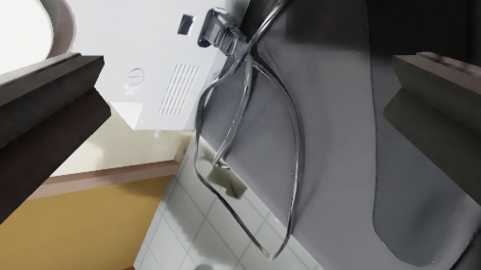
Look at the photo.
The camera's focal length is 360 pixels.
To line up with the black power cord at column 221, row 34, the gripper must shift left.
From the end effector fingertips to the surface at column 184, row 58 it is 242 millimetres.
The black power cord at column 221, row 34 lies at roughly 339 millimetres from the camera.
